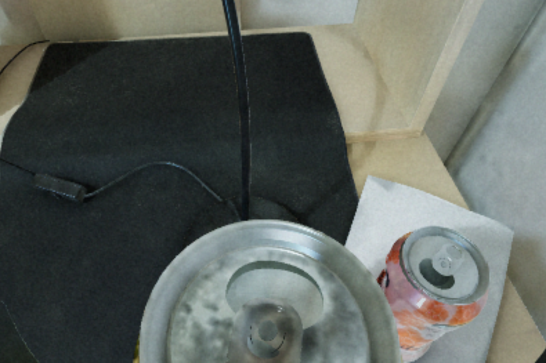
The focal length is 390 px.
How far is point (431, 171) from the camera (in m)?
0.460
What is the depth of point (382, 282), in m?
0.313
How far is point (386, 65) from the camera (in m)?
0.526
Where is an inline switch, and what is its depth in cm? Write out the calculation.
Pixel: (69, 191)
Endpoints: (32, 180), (82, 195)
Span in the image = √((82 − 32)² + (195 − 180)²) = 52 px
Physical span ≈ 5.8 cm
Depth = focal length × physical span / span in the image = 390 × 5.8 / 52 = 43.5 cm
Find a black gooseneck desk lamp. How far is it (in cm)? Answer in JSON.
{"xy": [238, 204], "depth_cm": 40.1}
